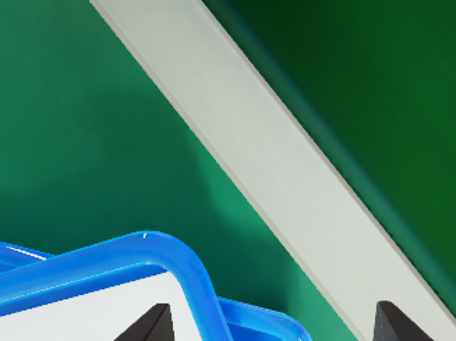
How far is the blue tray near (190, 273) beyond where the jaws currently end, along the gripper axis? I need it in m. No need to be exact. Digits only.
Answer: 0.05
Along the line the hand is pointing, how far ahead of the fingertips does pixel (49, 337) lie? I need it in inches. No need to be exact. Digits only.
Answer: 3
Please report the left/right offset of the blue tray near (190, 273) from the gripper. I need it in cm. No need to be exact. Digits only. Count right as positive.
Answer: -3
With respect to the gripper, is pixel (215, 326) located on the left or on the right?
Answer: left
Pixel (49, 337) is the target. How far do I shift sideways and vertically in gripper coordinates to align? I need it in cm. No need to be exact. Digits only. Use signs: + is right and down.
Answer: (-10, 8)
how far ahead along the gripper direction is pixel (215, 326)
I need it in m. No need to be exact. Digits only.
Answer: 0.04
